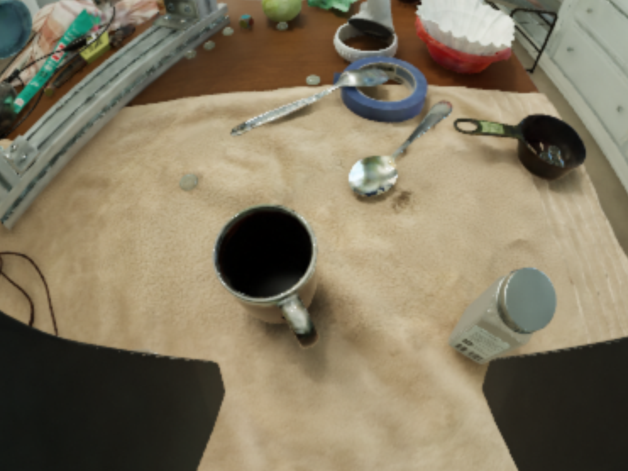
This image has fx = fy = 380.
Pixel [203, 326] has a depth from the camera of 317 millimetres.
The metal frame rack at [63, 122] has a depth from the camera of 410 millimetres.
The jar lid at [535, 304] has a depth from the camera of 207 millimetres.
The red bowl at [444, 51] has a depth from the camera of 447 millimetres.
The dark brown mug at [268, 271] has a depth from the camera of 334 millimetres.
